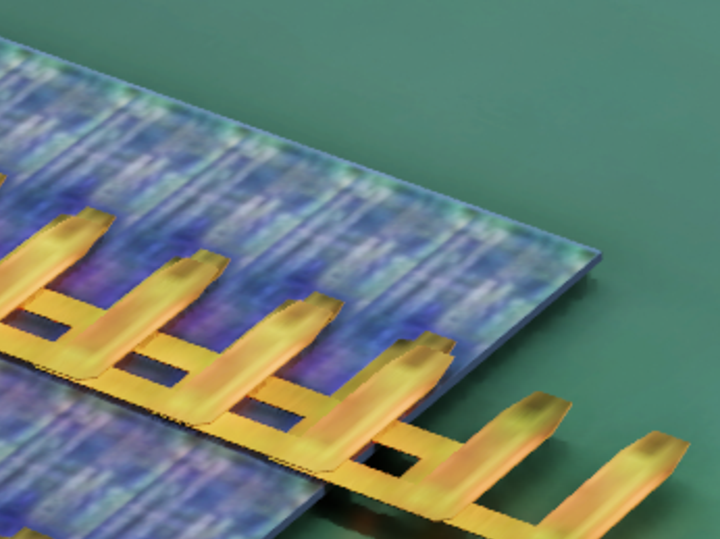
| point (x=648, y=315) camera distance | 62 cm |
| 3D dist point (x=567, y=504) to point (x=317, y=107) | 8 cm |
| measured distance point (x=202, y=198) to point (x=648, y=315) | 5 cm |
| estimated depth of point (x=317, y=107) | 65 cm |
